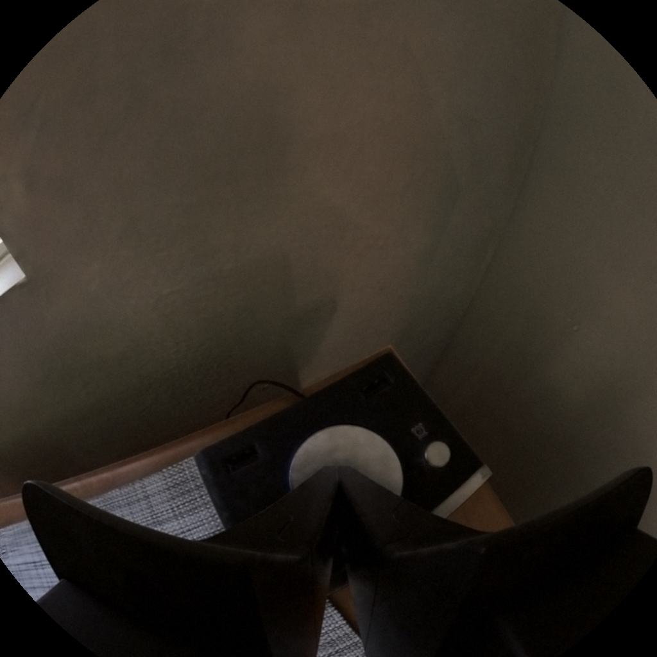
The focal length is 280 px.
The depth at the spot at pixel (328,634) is 8.1 cm.
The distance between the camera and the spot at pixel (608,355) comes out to 20.7 cm.
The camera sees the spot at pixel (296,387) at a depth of 34.5 cm.
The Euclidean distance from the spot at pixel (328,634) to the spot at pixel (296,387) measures 28.1 cm.
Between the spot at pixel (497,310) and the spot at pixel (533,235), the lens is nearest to the spot at pixel (533,235).
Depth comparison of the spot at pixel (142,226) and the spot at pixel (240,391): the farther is the spot at pixel (240,391).
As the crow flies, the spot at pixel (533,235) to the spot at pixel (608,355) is 17.7 cm.
